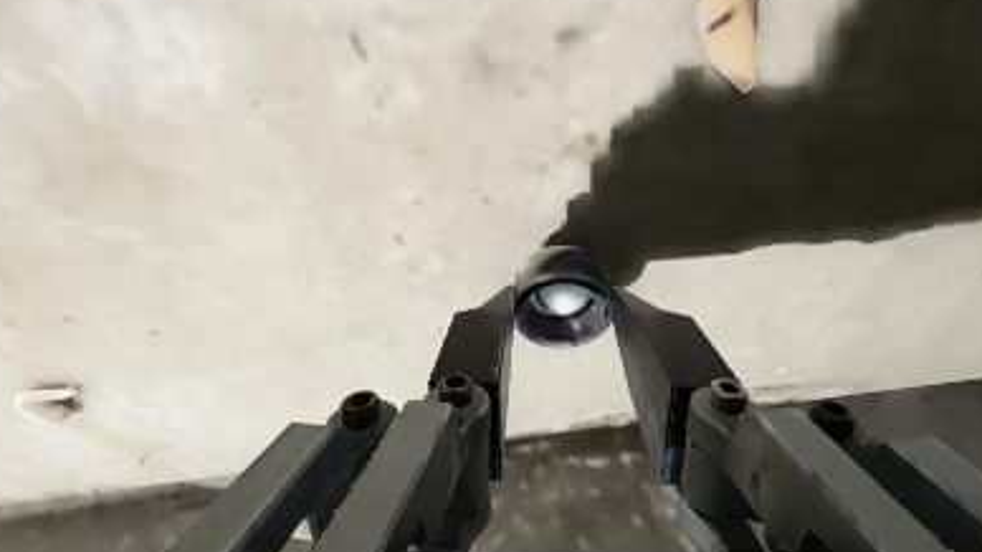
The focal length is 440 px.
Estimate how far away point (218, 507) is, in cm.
4.0
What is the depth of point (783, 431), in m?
0.051
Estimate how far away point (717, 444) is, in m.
0.062
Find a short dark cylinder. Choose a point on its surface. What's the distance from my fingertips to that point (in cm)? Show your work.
Where the fingertips would meet: pixel (563, 295), depth ≈ 13.3 cm
Short dark cylinder: pixel (583, 302), depth ≈ 14.3 cm
Ahead = object depth - fingertip depth = 14.3 - 13.3 = 1.0 cm
Right of the fingertips ≈ 0.8 cm
Down from the fingertips ≈ 0.4 cm
Distance = √(ahead² + right² + down²) = √(1.0² + 0.8² + 0.4²) = 1.3 cm
